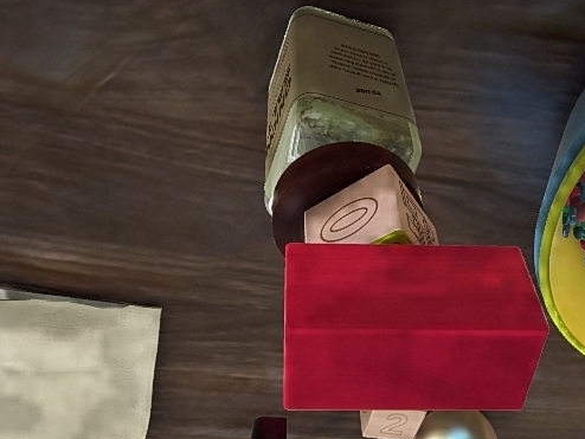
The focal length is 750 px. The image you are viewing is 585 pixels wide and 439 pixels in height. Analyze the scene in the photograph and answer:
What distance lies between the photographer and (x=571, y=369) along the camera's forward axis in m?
0.420

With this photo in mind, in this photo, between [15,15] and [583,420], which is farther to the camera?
[583,420]

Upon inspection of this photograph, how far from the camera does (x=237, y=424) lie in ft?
1.470

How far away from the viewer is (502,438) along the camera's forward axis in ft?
1.509

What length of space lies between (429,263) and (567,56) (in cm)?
16.6

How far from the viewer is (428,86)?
1.016ft

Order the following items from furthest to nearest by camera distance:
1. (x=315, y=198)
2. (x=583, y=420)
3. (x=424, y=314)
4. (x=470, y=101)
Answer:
(x=583, y=420), (x=470, y=101), (x=315, y=198), (x=424, y=314)

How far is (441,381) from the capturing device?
6.74 inches

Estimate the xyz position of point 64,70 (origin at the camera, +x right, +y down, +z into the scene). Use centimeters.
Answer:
(-9.1, -6.0, 30.5)

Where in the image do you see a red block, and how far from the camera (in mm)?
[443,316], 163 mm

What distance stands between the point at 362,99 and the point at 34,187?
173 millimetres

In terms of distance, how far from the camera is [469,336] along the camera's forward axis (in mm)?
162

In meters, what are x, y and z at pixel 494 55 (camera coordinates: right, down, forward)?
(0.082, -0.067, 0.301)

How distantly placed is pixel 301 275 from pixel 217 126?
6.34 inches

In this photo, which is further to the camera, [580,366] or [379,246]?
[580,366]

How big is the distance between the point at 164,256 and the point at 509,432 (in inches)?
9.69

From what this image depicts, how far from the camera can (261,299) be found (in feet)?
1.261

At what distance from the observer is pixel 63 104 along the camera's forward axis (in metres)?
0.315
